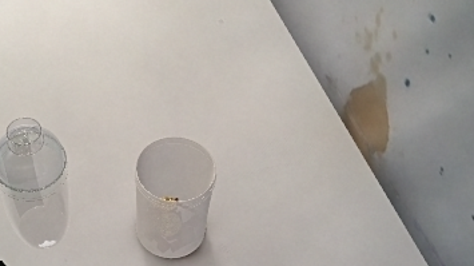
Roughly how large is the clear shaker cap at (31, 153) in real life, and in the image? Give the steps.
Real size ≈ 8.0 cm
Opposite edges: (10, 188), (48, 129)
Apparent size = √((48 - 10)² + (188 - 129)²) = 70 px
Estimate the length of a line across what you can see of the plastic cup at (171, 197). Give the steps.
Real size ≈ 9.0 cm
Opposite edges: (136, 197), (210, 197)
Apparent size = 210 - 136 = 74 px
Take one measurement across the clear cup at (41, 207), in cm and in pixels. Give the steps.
Real size ≈ 8.0 cm
Opposite edges: (6, 214), (70, 203)
Apparent size = √((70 - 6)² + (214 - 203)²) = 65 px
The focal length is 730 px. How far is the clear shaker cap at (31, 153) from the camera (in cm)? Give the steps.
Depth = focal length · real size / apparent size = 730 · 8.0 / 70 = 83.4 cm
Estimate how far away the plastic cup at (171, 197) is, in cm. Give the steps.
Depth = focal length · real size / apparent size = 730 · 9.0 / 74 = 88.8 cm
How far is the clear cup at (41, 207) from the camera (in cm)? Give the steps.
Depth = focal length · real size / apparent size = 730 · 8.0 / 65 = 89.8 cm
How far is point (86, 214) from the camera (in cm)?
99.7
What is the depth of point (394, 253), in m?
0.963
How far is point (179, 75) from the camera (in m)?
1.135
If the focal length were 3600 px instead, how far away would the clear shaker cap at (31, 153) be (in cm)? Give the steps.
Depth = focal length · real size / apparent size = 3600 · 8.0 / 70 = 411.4 cm
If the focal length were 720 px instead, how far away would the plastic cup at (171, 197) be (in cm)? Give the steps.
Depth = focal length · real size / apparent size = 720 · 9.0 / 74 = 87.6 cm
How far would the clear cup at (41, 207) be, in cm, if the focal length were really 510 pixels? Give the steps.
Depth = focal length · real size / apparent size = 510 · 8.0 / 65 = 62.8 cm
